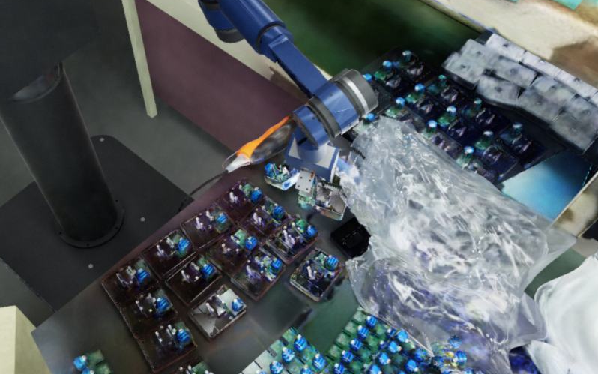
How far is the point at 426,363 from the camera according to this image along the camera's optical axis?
1102 millimetres

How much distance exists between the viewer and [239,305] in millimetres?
1127

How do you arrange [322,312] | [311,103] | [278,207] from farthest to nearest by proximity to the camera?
[278,207] → [322,312] → [311,103]

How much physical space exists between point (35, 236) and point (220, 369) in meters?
0.819

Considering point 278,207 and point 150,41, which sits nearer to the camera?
point 278,207

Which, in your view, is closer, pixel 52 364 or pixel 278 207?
pixel 52 364

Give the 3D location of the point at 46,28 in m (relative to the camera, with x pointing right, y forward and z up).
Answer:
(-0.448, 1.045, 0.282)

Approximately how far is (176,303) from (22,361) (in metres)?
0.447

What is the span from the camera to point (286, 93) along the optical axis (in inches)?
66.73

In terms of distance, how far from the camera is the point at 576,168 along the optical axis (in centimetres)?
138.6

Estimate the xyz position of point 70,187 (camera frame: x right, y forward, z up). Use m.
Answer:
(-0.546, 1.398, -0.002)

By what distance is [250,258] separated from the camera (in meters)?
1.217

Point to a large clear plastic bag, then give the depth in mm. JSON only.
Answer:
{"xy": [439, 224], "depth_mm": 1140}

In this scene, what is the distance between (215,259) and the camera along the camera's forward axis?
121.0cm

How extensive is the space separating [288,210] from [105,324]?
448 mm

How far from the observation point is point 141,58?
6.863 feet

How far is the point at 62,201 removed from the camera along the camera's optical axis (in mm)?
1438

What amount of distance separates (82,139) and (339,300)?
678mm
